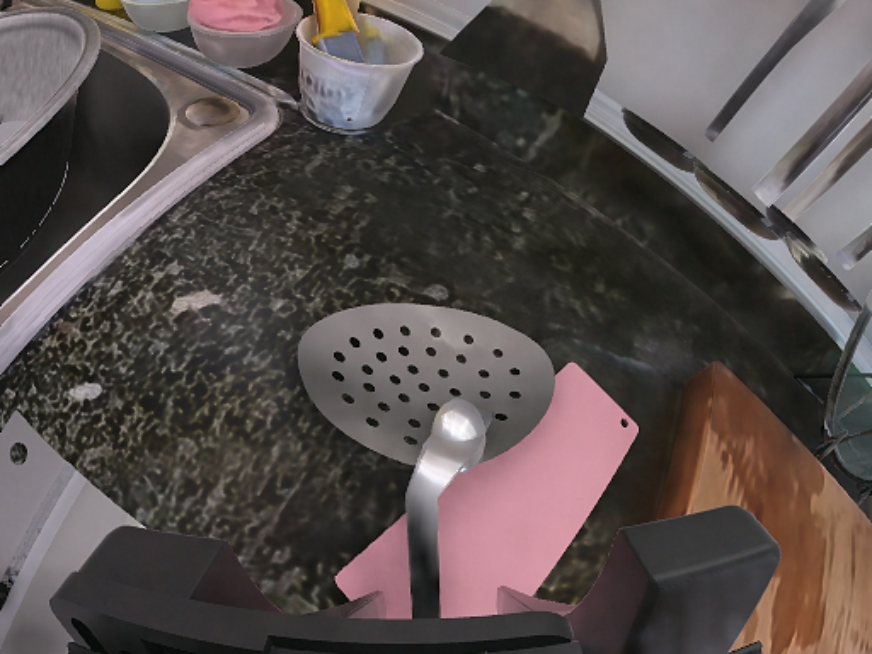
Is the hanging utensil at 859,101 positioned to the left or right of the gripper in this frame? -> right
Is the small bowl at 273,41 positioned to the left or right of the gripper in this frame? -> left
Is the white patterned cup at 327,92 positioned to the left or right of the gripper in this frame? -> left
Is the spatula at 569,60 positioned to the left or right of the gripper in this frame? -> right
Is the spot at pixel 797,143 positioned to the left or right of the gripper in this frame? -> right
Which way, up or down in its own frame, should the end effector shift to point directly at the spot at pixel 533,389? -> up
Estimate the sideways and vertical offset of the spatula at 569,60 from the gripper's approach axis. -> right: 2.8 inches, up: 8.3 inches
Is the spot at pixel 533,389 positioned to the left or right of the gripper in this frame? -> right
